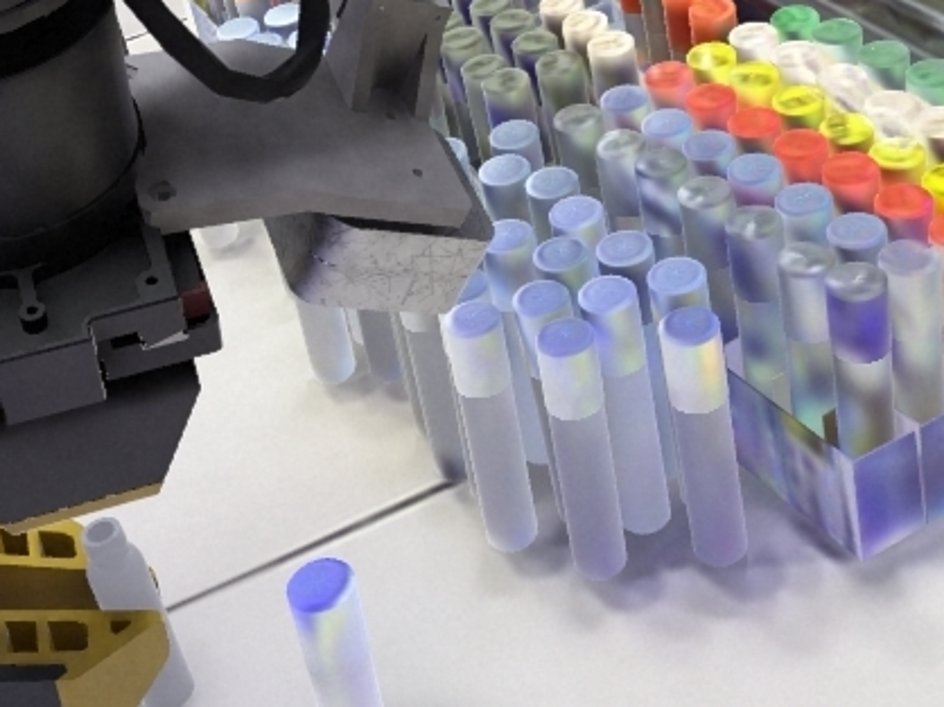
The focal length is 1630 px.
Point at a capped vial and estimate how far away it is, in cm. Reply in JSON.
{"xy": [845, 317], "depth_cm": 42.3}
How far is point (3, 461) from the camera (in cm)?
33.9
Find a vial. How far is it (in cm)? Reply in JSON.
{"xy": [466, 326], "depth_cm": 44.9}
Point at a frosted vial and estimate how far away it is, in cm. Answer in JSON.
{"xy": [120, 568], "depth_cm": 43.1}
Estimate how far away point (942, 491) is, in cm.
46.3
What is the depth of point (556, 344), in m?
0.432
